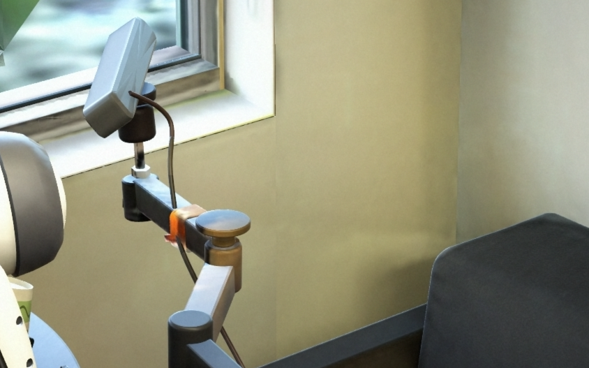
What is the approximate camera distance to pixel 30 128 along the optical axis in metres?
3.69

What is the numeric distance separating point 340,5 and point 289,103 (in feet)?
0.50

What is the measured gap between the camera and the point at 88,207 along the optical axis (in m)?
3.65

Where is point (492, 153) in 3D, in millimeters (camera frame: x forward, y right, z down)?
(3975, 286, -43)

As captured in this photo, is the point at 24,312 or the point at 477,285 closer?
the point at 24,312

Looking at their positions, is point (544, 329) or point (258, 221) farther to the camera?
point (258, 221)

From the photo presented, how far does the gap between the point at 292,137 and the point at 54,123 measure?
34.1cm

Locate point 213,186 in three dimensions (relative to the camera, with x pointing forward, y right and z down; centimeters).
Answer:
(377.2, -11.1, 0.4)

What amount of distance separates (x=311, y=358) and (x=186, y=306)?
155.6cm

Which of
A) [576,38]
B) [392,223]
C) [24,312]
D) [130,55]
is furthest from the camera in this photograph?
[392,223]

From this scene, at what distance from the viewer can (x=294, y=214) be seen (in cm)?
388.1

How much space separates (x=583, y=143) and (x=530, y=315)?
14.96 inches

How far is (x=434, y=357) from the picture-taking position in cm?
365.9

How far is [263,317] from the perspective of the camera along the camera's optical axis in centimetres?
391.1

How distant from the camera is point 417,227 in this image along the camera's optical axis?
4041 millimetres

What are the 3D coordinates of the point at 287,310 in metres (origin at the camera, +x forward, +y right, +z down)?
(3.936, -0.010, 0.181)

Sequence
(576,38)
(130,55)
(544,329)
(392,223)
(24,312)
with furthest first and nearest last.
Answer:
(392,223)
(576,38)
(544,329)
(24,312)
(130,55)

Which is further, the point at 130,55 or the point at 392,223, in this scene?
the point at 392,223

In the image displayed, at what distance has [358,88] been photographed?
387.6 centimetres

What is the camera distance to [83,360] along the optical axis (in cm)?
373.3

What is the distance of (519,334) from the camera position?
353.0 cm

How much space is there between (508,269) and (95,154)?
0.57 m

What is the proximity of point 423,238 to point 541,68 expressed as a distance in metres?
0.36
